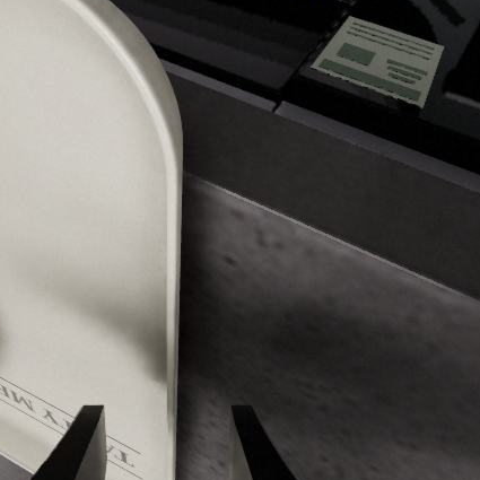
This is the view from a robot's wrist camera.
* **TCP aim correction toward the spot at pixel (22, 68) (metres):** 0.033 to the left, then 0.103 up
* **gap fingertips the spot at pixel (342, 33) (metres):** 0.181
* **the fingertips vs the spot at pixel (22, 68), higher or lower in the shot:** lower
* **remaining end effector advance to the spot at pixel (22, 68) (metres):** 0.005
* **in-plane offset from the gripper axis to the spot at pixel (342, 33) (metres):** 0.075 to the right, then 0.111 up
